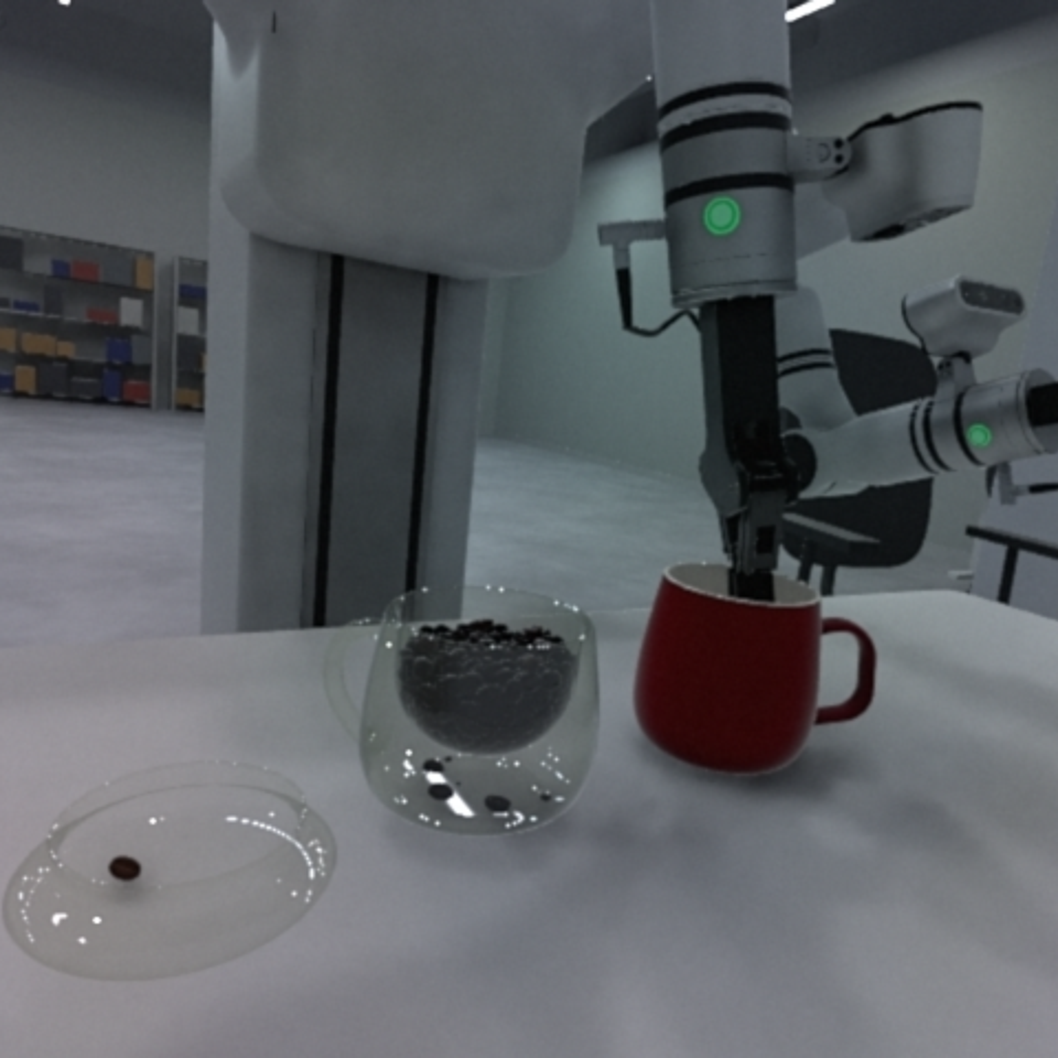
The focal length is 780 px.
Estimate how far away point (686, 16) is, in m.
0.31
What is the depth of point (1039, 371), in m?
0.51
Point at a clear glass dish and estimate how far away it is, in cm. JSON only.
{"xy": [258, 882], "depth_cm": 22.9}
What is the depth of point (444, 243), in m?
0.56
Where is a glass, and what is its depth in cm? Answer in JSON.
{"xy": [490, 763], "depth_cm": 27.7}
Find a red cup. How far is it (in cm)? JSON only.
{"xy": [693, 662], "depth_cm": 35.9}
